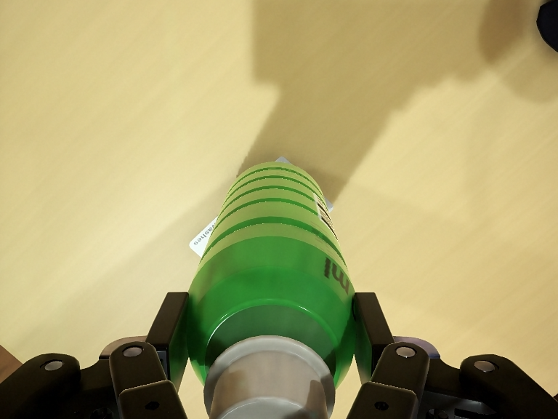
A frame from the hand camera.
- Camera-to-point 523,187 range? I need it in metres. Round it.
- 0.34 m
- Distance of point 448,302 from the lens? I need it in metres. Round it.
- 0.36 m
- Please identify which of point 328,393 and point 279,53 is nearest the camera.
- Point 328,393
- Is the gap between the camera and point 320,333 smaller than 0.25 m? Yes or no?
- Yes
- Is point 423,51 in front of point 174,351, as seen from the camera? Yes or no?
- No
